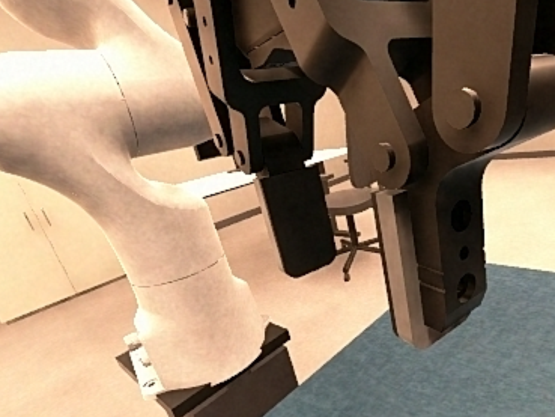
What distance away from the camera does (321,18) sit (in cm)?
6.1

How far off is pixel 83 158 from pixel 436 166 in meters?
0.41

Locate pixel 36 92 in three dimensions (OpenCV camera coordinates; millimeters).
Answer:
(-191, -94, 398)

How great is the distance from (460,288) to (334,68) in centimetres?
5.1

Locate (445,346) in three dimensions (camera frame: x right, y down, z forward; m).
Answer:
(0.213, 0.174, 0.399)

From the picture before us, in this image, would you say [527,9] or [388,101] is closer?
[527,9]

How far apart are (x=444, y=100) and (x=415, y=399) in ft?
1.26

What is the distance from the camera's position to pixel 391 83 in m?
0.06

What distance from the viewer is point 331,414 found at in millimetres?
364

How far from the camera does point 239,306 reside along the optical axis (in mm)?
506

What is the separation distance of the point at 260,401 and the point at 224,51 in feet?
1.63

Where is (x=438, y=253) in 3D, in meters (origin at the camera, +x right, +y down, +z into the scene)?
(0.031, 0.009, 0.063)

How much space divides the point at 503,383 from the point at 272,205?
1.162ft

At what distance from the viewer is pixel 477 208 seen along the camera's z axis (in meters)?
0.07

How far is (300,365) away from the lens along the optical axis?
1.60 metres

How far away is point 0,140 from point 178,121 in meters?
0.14

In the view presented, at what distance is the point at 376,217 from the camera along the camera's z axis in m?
0.07

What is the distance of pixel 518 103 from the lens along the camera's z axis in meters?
0.04

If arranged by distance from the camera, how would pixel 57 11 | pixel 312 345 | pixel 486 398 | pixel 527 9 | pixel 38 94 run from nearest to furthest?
pixel 527 9
pixel 486 398
pixel 38 94
pixel 57 11
pixel 312 345

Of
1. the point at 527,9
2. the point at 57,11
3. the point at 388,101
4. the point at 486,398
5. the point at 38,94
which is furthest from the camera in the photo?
the point at 57,11

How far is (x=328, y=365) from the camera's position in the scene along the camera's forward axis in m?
0.45

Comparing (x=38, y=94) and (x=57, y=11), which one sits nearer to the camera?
(x=38, y=94)
